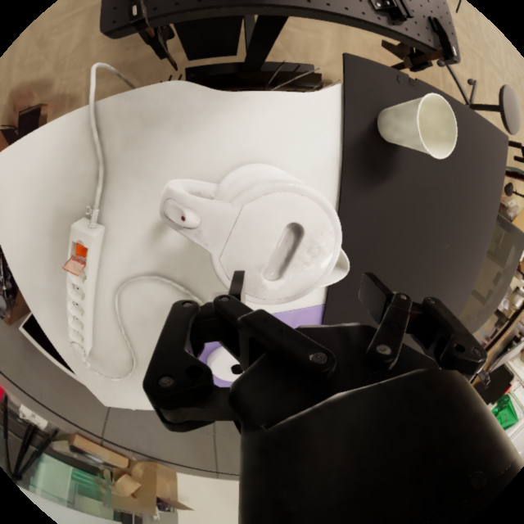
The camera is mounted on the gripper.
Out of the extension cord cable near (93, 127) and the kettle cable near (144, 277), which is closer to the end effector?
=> The kettle cable.
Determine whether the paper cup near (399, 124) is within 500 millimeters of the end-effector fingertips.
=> Yes.
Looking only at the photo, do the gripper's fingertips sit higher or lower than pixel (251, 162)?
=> Lower.
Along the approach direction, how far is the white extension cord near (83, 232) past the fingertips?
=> 111 millimeters.
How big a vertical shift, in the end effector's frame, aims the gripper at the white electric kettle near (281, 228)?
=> 31 millimeters up.
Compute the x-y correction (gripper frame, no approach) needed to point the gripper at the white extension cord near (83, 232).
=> 295 millimeters to the left and 16 millimeters up.
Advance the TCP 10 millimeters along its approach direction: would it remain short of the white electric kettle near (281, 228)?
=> Yes.
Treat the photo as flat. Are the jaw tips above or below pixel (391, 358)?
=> Above.
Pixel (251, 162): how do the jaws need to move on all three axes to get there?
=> 43 millimeters to the left, 93 millimeters up and 181 millimeters forward.
